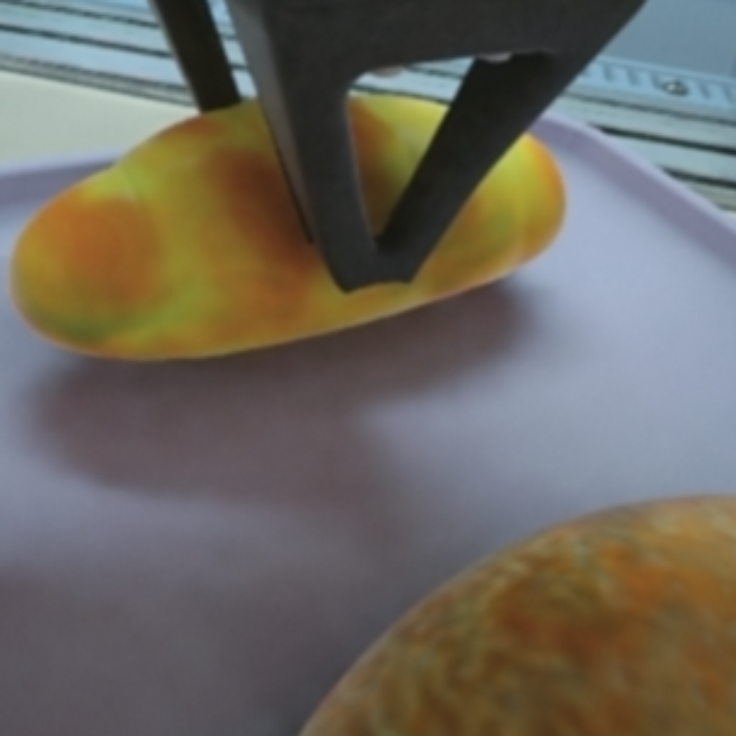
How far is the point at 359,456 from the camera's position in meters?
0.18

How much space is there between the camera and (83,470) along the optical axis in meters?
0.17

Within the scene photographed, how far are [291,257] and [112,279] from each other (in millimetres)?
33

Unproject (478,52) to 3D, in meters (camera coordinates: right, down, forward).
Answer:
(0.017, -0.048, 0.126)

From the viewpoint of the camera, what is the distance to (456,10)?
116 mm

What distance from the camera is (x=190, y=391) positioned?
18.4 centimetres

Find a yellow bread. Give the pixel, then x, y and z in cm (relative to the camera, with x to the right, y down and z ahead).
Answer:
[204,274], at (-3.0, -1.7, 15.6)

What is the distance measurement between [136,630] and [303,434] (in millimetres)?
50

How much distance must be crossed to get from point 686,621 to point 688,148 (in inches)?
10.42

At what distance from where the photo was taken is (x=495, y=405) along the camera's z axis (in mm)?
193

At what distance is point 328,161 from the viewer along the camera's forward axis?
13.4 cm

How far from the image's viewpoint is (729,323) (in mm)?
228

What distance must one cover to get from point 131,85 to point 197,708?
228 millimetres

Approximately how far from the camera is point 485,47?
0.12m

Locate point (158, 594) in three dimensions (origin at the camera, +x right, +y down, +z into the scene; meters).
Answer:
(-0.034, 0.036, 0.149)
